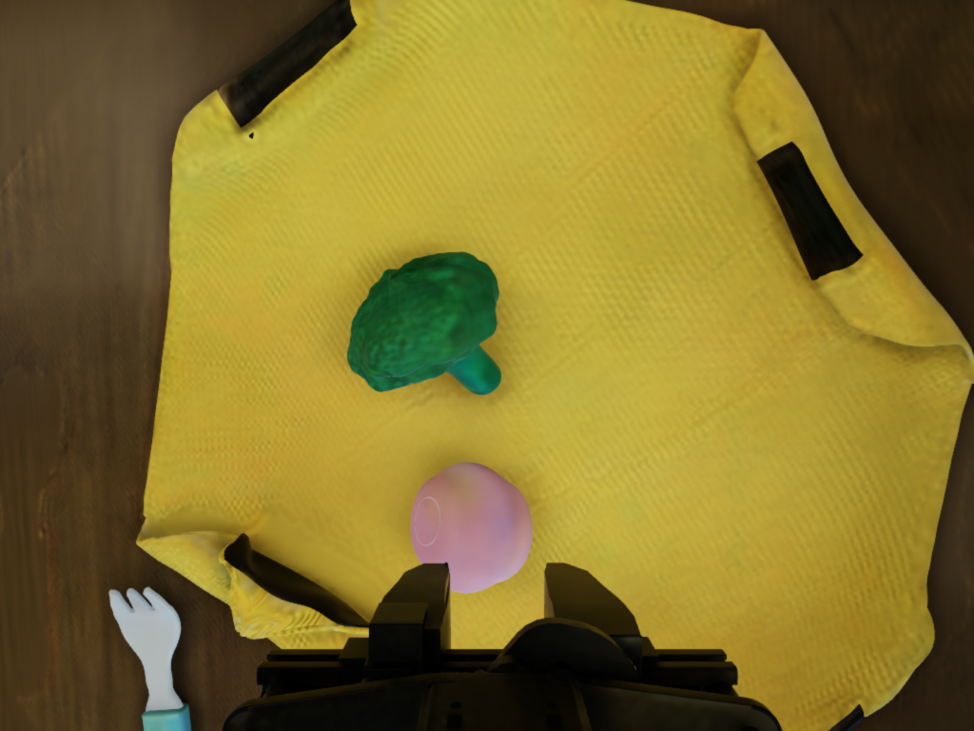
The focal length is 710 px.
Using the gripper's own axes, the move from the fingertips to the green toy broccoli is 2cm left, 8cm up and 2cm forward.
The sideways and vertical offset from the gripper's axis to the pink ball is 1cm left and 2cm up.
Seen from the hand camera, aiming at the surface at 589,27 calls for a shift up.
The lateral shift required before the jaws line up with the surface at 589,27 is 3cm right.
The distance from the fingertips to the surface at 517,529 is 4cm.
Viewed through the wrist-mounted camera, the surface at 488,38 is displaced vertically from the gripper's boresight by 18cm up.
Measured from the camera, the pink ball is 22cm away.
